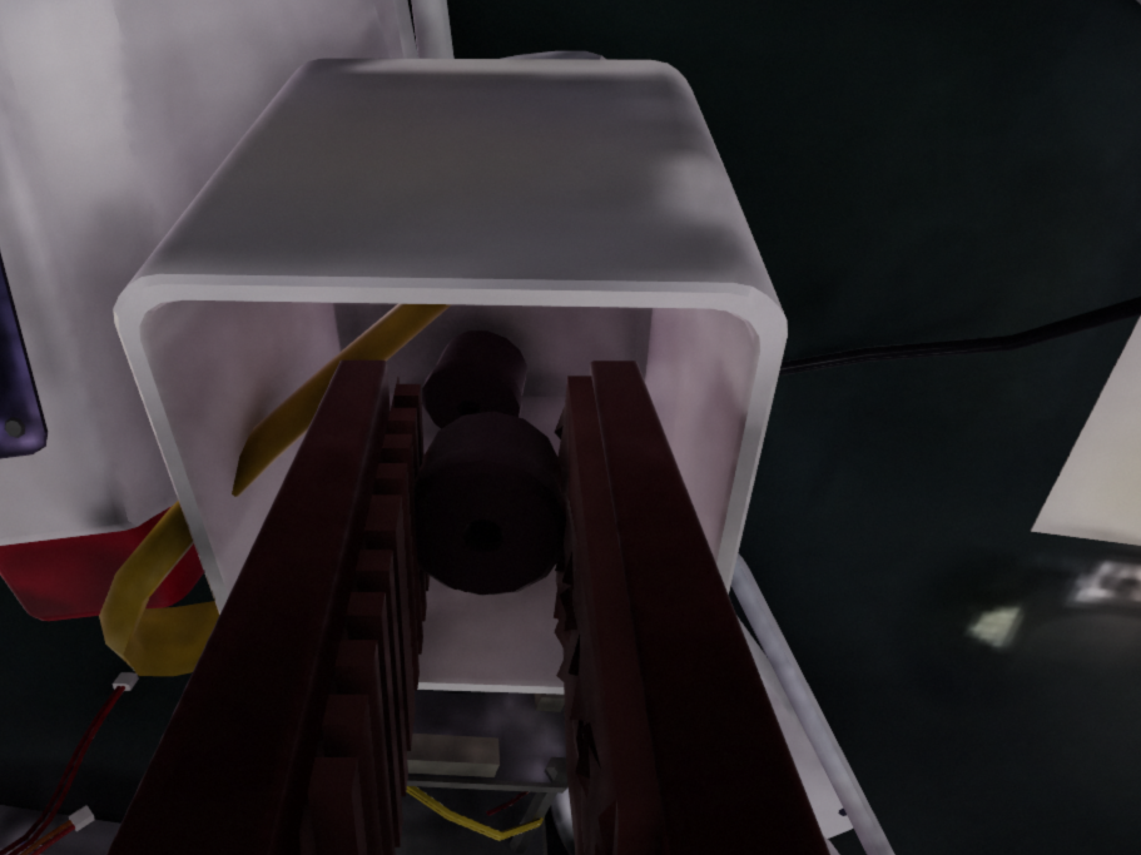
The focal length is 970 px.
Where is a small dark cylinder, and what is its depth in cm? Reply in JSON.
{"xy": [494, 545], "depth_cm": 7.6}
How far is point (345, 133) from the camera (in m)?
0.092
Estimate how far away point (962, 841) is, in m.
0.432
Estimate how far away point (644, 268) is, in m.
0.071
